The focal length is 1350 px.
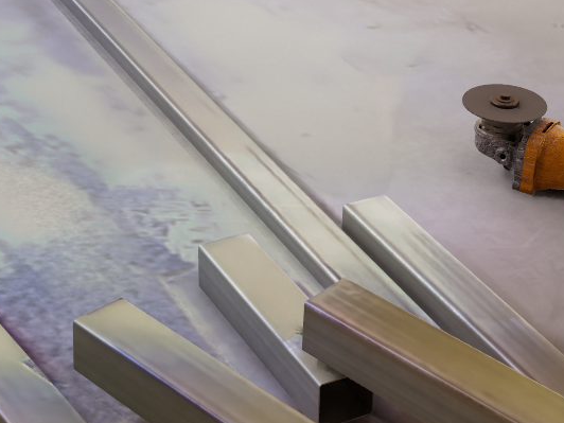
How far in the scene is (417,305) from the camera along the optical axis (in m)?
1.173

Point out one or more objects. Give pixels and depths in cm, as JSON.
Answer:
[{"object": "steel tube", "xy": [118, 335], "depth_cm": 101.6}, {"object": "long silver metal stud", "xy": [223, 147], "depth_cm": 141.4}]

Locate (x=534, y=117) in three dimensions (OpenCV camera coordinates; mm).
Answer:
(255, -95, 1366)

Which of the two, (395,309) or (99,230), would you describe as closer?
(395,309)

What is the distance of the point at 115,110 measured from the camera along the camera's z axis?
1.538 metres

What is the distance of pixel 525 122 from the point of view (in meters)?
1.358

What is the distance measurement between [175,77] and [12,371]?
0.593m

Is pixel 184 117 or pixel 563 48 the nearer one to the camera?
pixel 184 117

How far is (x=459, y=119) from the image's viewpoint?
1534mm

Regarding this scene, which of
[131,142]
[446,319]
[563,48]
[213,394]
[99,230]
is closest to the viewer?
[213,394]

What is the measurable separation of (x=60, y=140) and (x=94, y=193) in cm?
12.5

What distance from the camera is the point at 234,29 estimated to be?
174.3 cm

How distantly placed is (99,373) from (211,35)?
0.781m

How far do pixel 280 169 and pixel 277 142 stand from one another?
0.348 ft

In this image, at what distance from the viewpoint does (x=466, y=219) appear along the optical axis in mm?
1345

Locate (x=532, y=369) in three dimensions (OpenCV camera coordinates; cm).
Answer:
(19.7, 12.4, 106.1)

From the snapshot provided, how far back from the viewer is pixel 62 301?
47.67 inches

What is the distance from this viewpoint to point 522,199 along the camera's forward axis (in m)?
1.381
